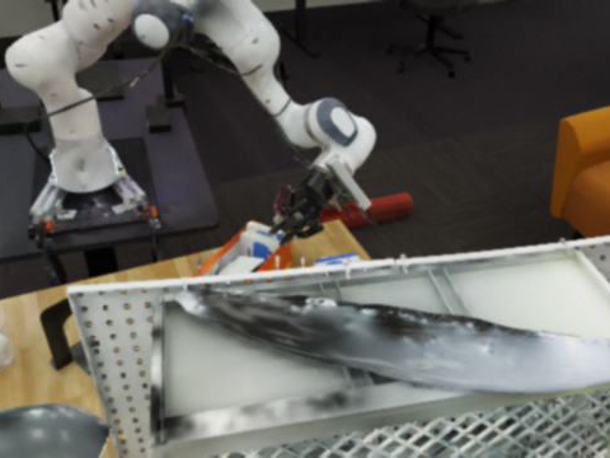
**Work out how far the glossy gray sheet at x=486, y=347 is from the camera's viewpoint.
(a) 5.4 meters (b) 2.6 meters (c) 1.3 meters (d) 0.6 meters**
d

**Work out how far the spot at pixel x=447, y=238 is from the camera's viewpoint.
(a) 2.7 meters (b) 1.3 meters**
a

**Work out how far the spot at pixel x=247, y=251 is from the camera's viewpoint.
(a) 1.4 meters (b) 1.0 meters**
a

